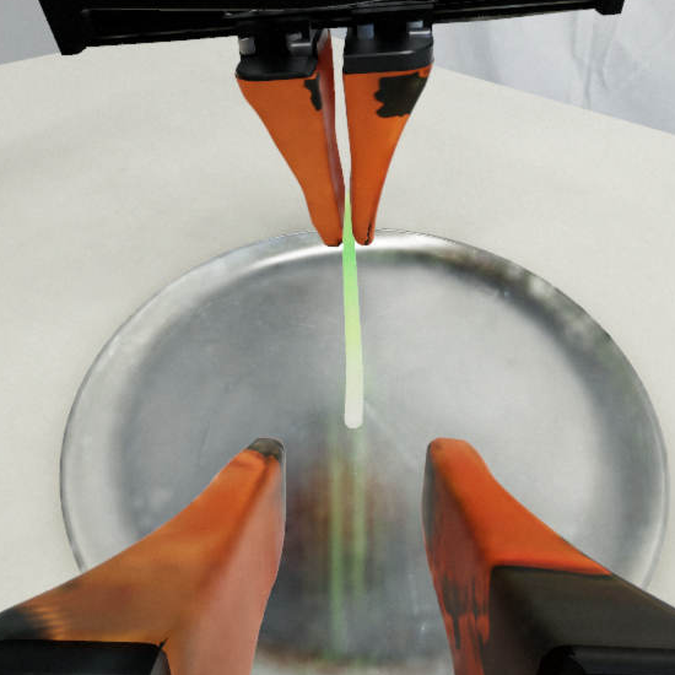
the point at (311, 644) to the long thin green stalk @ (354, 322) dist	4.4 inches
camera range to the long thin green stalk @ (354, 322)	6.2 inches
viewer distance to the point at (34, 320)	11.4 inches
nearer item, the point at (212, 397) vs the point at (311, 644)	the point at (311, 644)
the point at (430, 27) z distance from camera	5.6 inches
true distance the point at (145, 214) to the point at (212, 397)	7.5 inches
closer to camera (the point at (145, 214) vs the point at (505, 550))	the point at (505, 550)
